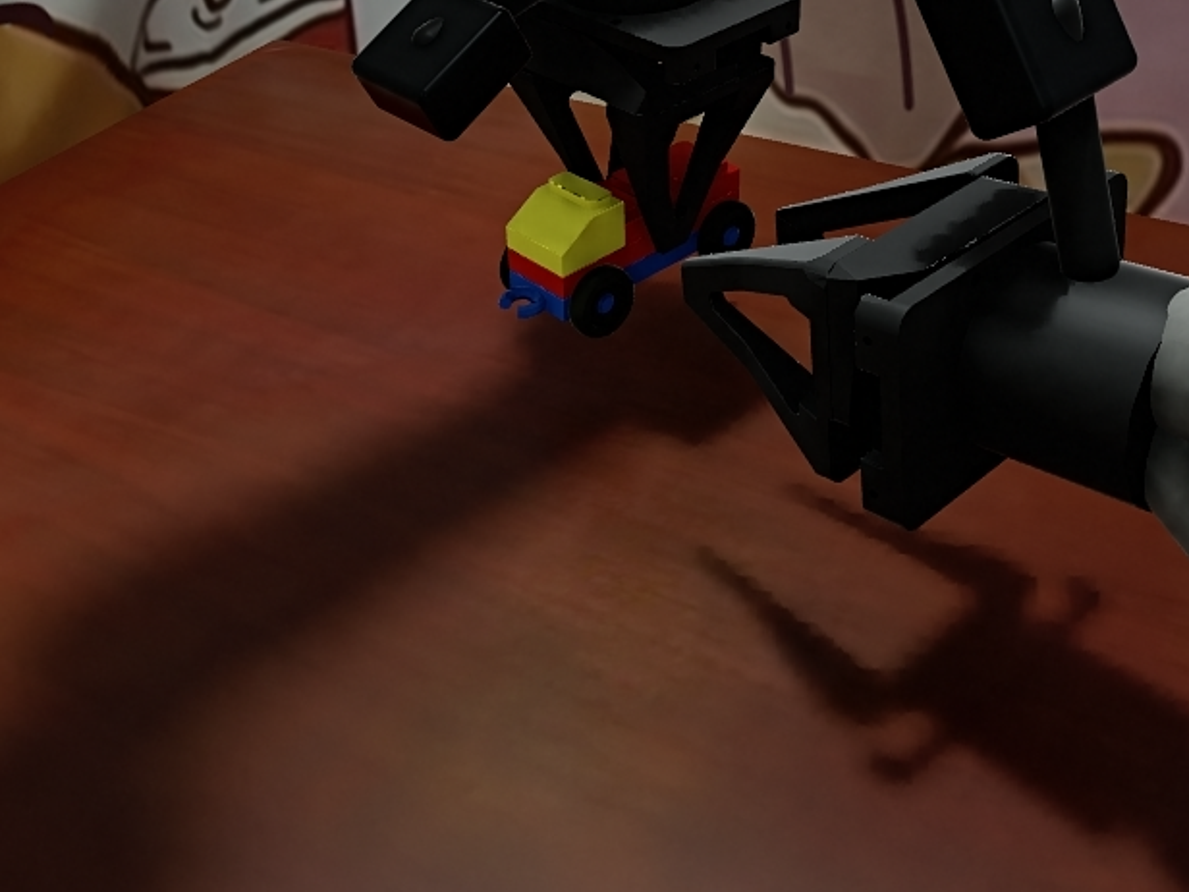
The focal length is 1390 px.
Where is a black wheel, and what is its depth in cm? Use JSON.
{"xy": [607, 275], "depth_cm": 50.5}
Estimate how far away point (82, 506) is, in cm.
51.7
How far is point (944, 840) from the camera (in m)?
0.377
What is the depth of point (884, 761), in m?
0.399
